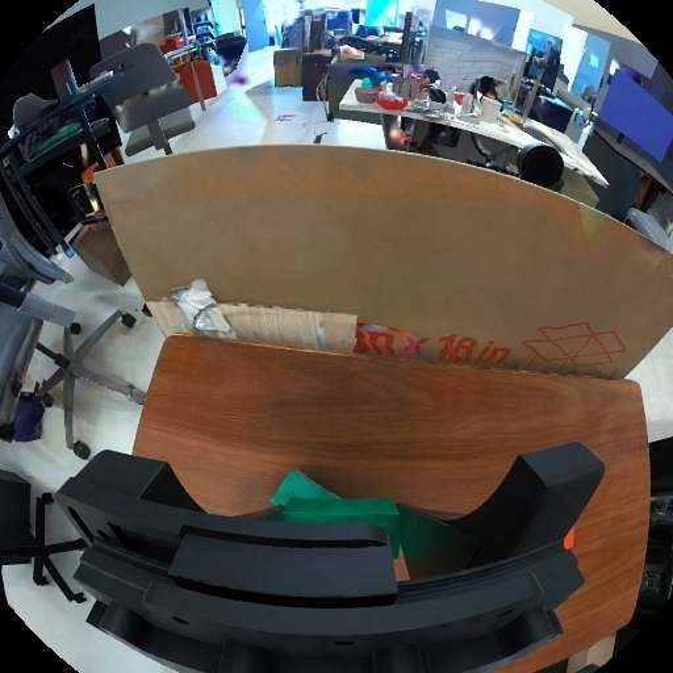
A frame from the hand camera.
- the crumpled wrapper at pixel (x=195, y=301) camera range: 24.8 cm
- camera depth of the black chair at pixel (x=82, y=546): 62.3 cm
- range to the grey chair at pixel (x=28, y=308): 46.1 cm
